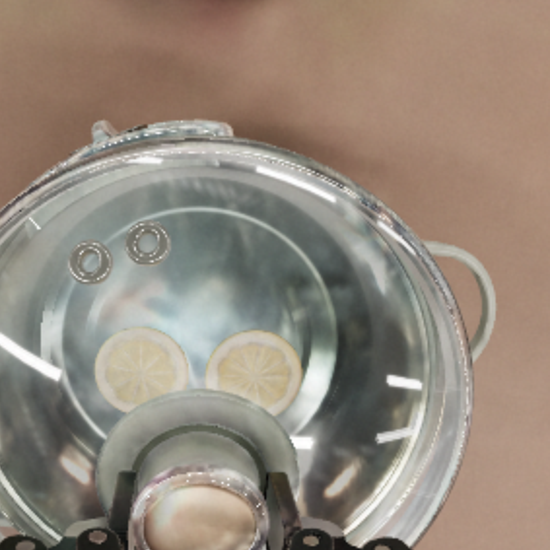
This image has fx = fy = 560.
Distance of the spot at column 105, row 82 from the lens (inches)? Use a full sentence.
The image puts the spot at column 105, row 82 at a depth of 13.3 inches.
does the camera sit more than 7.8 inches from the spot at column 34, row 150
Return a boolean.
True
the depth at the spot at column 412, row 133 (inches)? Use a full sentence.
The estimated depth of the spot at column 412, row 133 from the camera is 14.6 inches.
